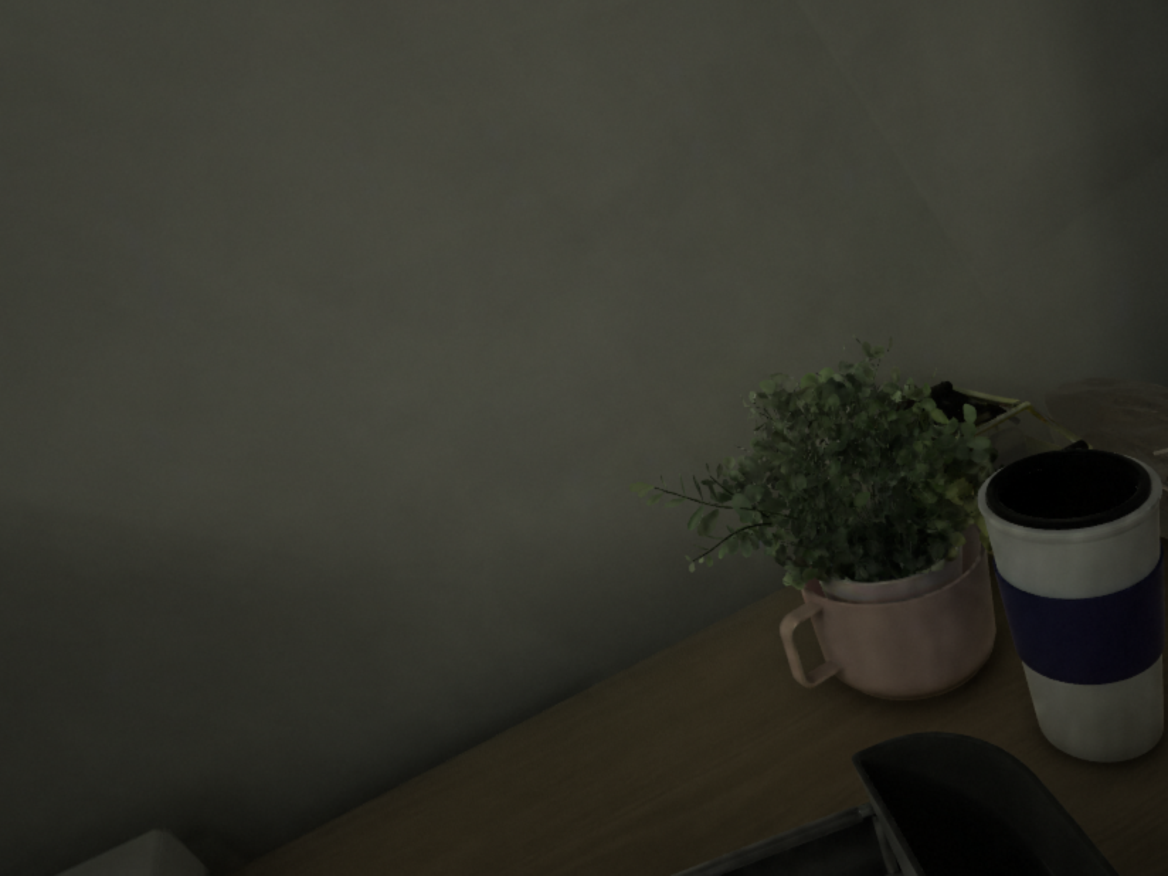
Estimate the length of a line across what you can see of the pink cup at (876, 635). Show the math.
True size ~ 13.7 cm
Endpoints: (789, 665), (992, 597)
Apparent size = sqrt((992 - 789)**2 + (665 - 597)**2) = 214 px
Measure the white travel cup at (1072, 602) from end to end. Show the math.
True size ~ 17.4 cm
Endpoints: (1068, 449), (1076, 756)
Apparent size = sqrt((1076 - 1068)**2 + (756 - 449)**2) = 307 px
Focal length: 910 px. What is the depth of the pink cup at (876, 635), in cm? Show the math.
Depth = focal length * true size / apparent size = 910 * 13.7 / 214 = 58.3 cm
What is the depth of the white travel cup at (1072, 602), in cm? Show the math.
Depth = focal length * true size / apparent size = 910 * 17.4 / 307 = 51.6 cm
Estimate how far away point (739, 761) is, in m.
0.596
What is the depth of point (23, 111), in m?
0.526
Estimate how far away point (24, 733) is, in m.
0.600
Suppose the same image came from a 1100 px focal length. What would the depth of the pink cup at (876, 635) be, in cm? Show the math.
Depth = focal length * true size / apparent size = 1100 * 13.7 / 214 = 70.4 cm
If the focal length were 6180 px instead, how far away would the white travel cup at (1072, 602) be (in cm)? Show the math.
Depth = focal length * true size / apparent size = 6180 * 17.4 / 307 = 350.3 cm
